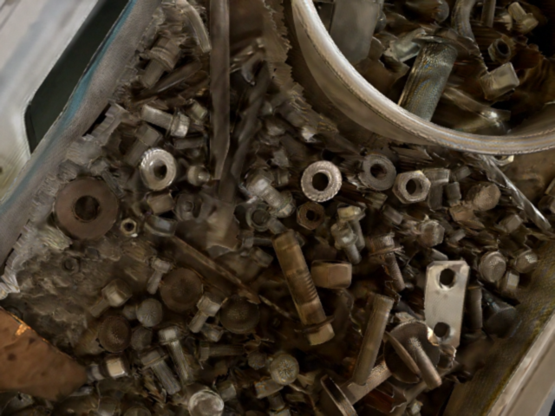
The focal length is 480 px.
Let me know the depth of the surface at column 310, row 209. A rough figure will do. Answer: 24 cm
From the camera, how far is the round container at column 401, row 121? A rough figure will do. Answer: 14 cm
I need to know which is nearer the camera, the surface at column 404, row 114 or the tray at column 45, row 159. Answer: the surface at column 404, row 114
What's the range from the camera to the surface at column 170, row 192? A rough figure will do. Answer: 24 cm
What's the camera-distance offset of the surface at column 233, row 380 beyond the surface at column 537, row 85? A rough figure will do. Answer: 4 cm
Is the separation between the surface at column 463, row 327 and the camera under 9.6 cm? (yes/no) Answer: no
What's the depth of the surface at column 37, row 354 in this frame? A rough figure will do. Answer: 23 cm
Could you tell me how far apart the round container at column 401, row 121 and the tray at column 45, row 159 really are? A rough figure will do. Answer: 16 cm
